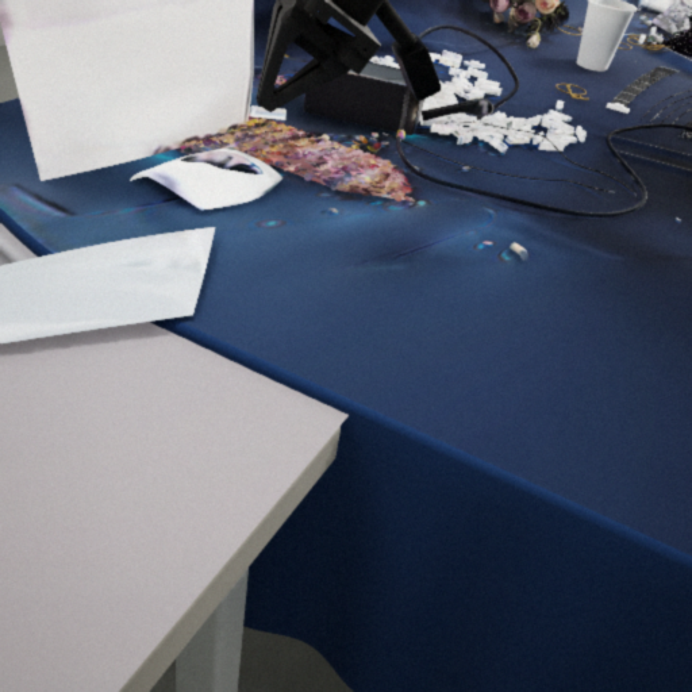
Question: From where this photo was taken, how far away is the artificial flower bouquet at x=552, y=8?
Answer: 1184 mm

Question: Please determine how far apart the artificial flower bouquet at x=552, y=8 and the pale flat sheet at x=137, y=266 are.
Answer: 950 mm

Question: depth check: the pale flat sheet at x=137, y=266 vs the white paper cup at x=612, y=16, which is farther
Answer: the white paper cup

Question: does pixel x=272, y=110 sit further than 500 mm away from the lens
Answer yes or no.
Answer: yes

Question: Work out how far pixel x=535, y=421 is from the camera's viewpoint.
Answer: 463 mm

